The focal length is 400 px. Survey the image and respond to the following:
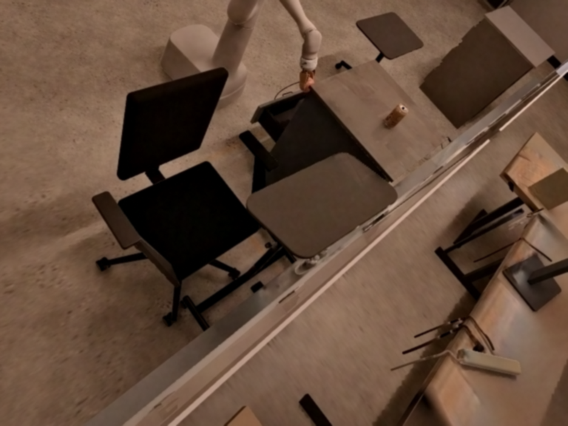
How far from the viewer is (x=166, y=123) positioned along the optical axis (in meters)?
1.490

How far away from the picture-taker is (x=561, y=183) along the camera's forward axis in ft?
7.904

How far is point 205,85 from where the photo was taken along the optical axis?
1.454 metres

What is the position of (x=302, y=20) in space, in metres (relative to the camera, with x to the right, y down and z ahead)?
(0.088, -0.931, 1.912)

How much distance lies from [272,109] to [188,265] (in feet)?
3.713

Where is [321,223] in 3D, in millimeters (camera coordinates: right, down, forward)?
(129, 37, 1371)

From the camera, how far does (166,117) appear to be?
4.791ft

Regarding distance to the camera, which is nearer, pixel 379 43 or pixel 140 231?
pixel 140 231

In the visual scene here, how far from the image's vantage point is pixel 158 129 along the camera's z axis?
1494mm

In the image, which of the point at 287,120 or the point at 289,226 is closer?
the point at 289,226

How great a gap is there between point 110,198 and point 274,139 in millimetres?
1152

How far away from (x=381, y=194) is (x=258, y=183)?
59.2 centimetres

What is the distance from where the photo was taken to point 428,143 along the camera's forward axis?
6.974 ft

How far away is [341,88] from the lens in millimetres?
2035

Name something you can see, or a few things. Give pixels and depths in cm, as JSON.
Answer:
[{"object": "monitor stand", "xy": [529, 285], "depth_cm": 208.3}, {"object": "brown rectangular panel", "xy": [547, 187], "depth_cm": 247.4}, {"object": "power strip", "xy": [508, 368], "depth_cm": 171.3}, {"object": "office chair", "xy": [174, 118], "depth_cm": 150.6}, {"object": "orange patterned can", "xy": [400, 110], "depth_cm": 195.3}, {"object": "small side table", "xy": [298, 200], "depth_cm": 141.4}]

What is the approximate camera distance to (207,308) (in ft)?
6.574

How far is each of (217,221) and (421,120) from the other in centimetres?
126.5

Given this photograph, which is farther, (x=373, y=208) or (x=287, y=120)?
(x=287, y=120)
